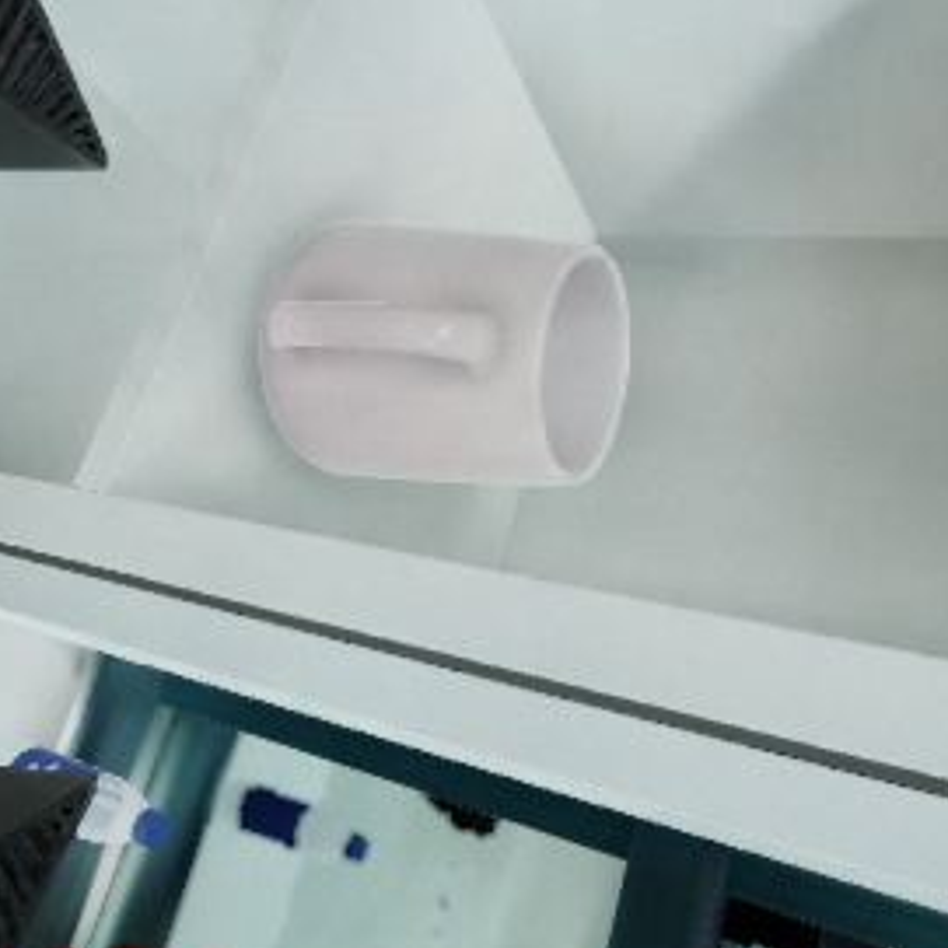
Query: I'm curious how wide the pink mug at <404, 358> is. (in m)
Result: 0.077m.
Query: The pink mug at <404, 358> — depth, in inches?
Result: 10.7in.
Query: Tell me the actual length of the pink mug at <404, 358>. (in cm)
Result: 12.0cm.
